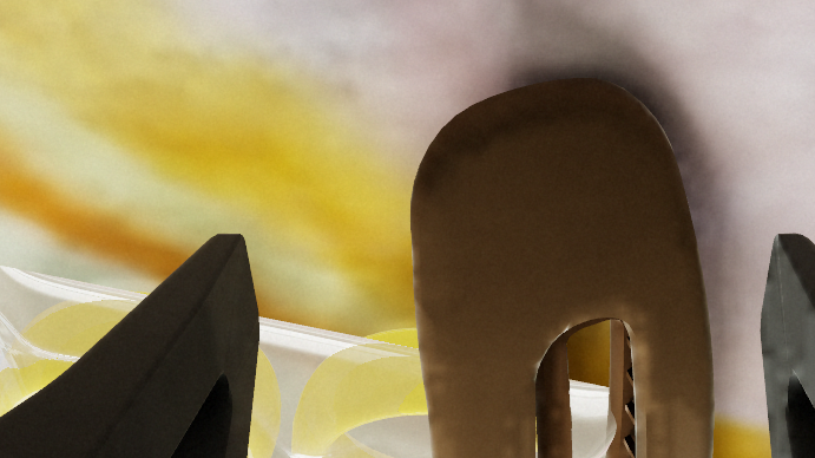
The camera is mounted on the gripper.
how far do I still have to push forward to be even with the spot at (165, 274)
Measure in cm. Return JSON.
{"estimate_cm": 2.0}
The gripper tips — how far from the spot at (102, 117) (cm)? Return JSON.
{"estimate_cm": 5.0}
how far in front of the tool tip is the spot at (130, 87), along the approach
Measure in cm. Return JSON.
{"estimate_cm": 1.7}
Lateral offset, tool tip to the spot at (130, 87) (cm)? Return JSON. Positive means right.
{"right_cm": -4.2}
How far to the side of the end effector does the spot at (165, 274) lie (cm)? Return JSON. Positive means right.
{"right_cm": -4.4}
